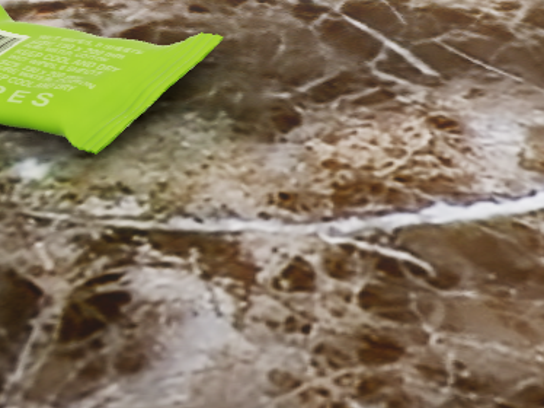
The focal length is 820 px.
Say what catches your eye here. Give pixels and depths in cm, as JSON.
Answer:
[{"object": "green packet", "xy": [85, 76], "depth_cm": 21.5}]

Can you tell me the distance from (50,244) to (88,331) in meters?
0.028

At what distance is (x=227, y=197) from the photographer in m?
0.194

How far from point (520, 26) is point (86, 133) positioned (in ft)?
0.428

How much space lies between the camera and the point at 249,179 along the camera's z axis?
19.8 centimetres

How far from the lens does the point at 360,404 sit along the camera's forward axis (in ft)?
0.491

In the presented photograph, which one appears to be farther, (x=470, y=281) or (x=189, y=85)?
(x=189, y=85)

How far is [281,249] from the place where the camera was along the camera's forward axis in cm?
18.0

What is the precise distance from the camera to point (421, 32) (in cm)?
24.4

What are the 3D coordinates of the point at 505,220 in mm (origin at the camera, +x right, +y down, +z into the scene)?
(53, 4, 182)

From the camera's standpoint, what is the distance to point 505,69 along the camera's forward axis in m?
0.227

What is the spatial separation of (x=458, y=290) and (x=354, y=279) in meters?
0.022

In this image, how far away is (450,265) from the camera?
0.173 m

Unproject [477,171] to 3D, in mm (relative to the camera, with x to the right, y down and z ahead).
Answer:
(50, -8, 196)

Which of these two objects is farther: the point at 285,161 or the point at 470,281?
the point at 285,161

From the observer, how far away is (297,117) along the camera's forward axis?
216 mm
